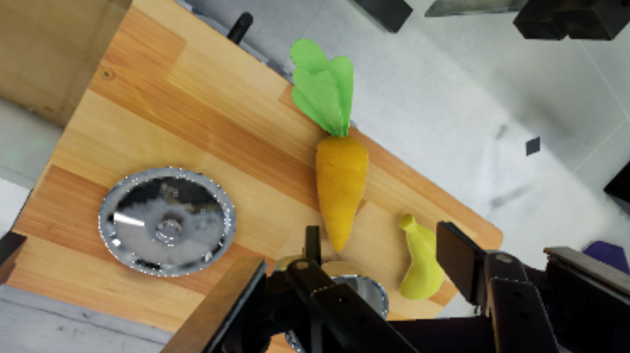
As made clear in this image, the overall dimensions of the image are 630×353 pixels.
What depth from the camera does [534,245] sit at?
126.9 cm

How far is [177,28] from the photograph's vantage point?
0.20m

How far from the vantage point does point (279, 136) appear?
243 mm

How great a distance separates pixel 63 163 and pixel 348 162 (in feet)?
0.64

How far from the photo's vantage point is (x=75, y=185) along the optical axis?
0.23 m

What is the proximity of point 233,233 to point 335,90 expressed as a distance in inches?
5.57

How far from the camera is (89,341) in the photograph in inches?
9.96

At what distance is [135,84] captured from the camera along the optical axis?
0.20 meters

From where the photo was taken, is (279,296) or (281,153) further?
(281,153)

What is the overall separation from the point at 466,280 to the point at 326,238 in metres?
0.17

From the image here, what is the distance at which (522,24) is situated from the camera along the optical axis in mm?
183

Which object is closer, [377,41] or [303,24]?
[303,24]

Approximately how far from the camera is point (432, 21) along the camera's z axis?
0.80m

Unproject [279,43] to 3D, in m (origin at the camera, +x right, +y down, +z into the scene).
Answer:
(-0.085, -0.318, 0.741)

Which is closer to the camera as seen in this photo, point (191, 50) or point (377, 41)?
point (191, 50)

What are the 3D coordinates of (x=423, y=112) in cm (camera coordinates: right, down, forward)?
(31.1, -18.5, 90.9)

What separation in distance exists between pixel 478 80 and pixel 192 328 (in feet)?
3.31
